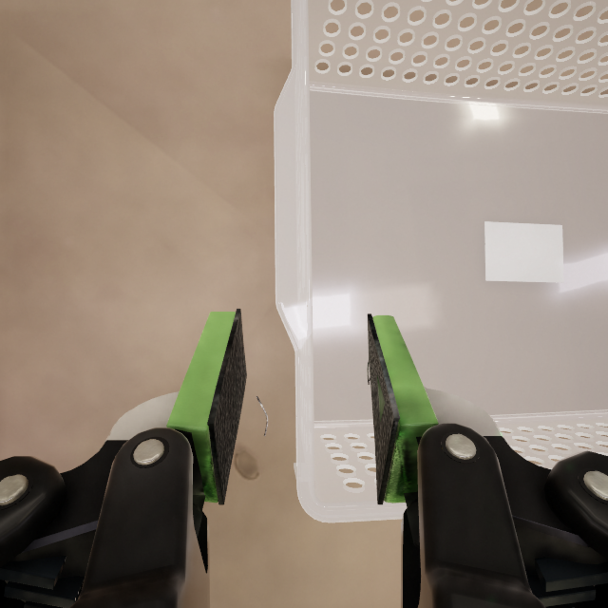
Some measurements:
**Question:** Specify the displacement of the fingertips to point (285,593), resolved along the gripper's left-right, up-down and forward-back axes.
A) left by 1 cm / down by 17 cm / forward by 1 cm
B) left by 1 cm / up by 17 cm / forward by 1 cm
**Answer:** A

**Question:** Looking at this photo, what's the depth of point (14,256)?
A) 6 cm
B) 11 cm
C) 19 cm
**Answer:** C

**Question:** What's the left-right, up-down, front-back correction to get the jaws on point (6,392)?
A) left by 14 cm / down by 7 cm / forward by 5 cm
B) left by 14 cm / up by 7 cm / forward by 5 cm
C) right by 14 cm / down by 7 cm / forward by 5 cm
D) right by 14 cm / up by 7 cm / forward by 5 cm
**Answer:** A

